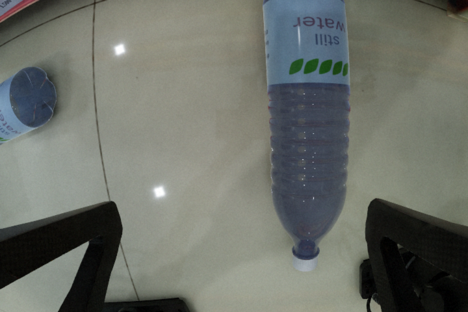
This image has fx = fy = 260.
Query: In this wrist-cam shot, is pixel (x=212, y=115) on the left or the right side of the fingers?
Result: Left.
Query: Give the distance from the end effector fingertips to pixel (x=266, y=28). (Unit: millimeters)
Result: 186 millimeters.
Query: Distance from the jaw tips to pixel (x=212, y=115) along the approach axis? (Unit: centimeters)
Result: 20.1 centimeters.
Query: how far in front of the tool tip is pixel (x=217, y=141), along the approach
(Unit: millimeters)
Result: 196 millimeters.
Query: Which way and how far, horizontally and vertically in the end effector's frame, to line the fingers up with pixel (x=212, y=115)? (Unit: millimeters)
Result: 38 millimeters left and 12 millimeters down.
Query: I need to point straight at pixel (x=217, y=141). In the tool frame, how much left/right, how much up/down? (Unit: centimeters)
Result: 3.3 centimeters left and 4.0 centimeters down.
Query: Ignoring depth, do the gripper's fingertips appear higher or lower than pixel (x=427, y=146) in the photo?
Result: Lower.
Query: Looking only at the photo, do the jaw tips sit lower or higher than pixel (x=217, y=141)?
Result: Lower.
